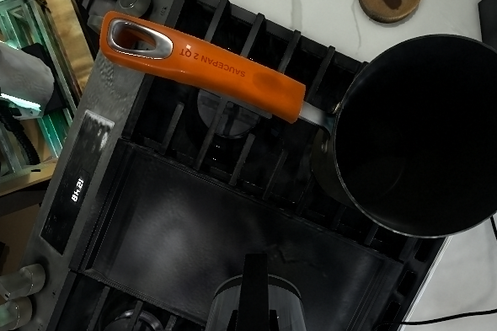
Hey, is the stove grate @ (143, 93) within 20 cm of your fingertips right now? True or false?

false

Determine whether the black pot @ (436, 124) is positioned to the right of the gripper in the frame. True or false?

true

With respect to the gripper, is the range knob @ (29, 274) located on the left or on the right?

left

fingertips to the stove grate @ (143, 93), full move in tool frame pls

left 0.176 m, up 0.283 m and forward 0.055 m

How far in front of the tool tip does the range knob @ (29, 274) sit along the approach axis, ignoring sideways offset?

0.128 m

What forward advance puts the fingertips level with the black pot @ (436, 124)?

0.013 m

